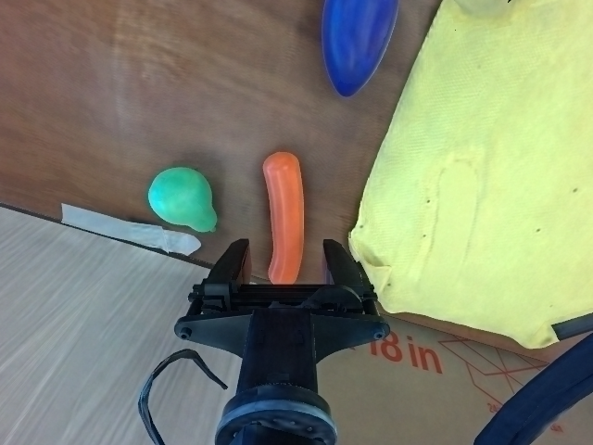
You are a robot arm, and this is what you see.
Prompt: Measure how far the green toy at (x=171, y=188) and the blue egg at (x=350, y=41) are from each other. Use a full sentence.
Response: The segment joining the green toy at (x=171, y=188) and the blue egg at (x=350, y=41) has a length of 13 cm.

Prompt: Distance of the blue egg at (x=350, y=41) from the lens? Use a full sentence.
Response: The photo places the blue egg at (x=350, y=41) at a depth of 14 cm.

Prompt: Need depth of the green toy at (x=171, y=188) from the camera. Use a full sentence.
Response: The camera sees the green toy at (x=171, y=188) at a depth of 17 cm.

